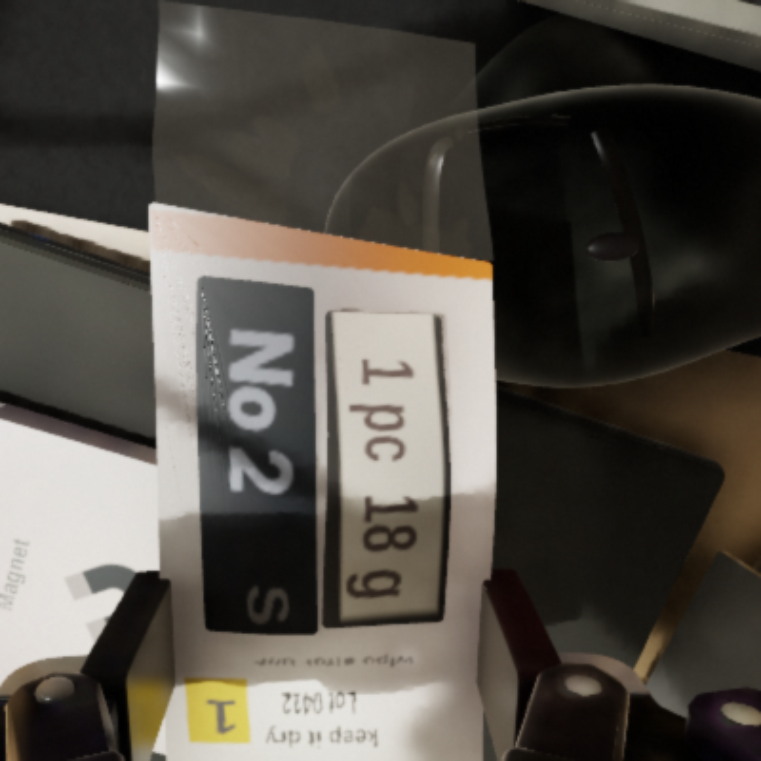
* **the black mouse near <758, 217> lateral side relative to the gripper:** right
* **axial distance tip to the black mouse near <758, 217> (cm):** 4.4
